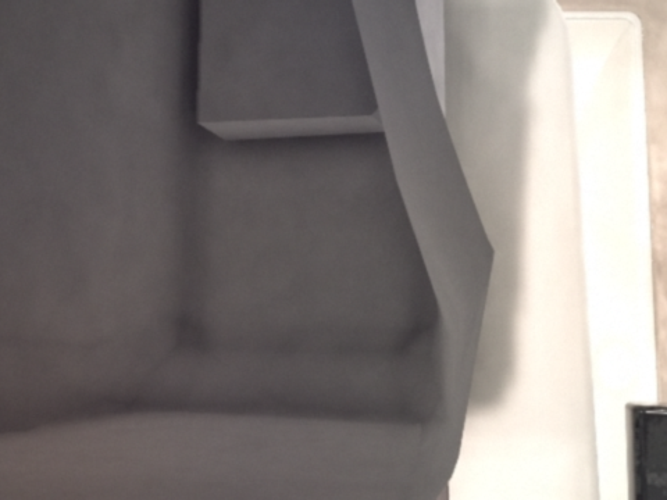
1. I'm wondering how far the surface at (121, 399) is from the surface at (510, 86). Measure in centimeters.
~6.5 cm
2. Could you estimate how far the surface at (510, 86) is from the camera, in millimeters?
~83 mm
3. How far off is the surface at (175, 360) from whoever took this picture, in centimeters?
~7.4 cm
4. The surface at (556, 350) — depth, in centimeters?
~8.1 cm
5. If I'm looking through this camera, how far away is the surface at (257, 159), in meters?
~0.077 m
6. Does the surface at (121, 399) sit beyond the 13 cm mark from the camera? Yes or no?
no
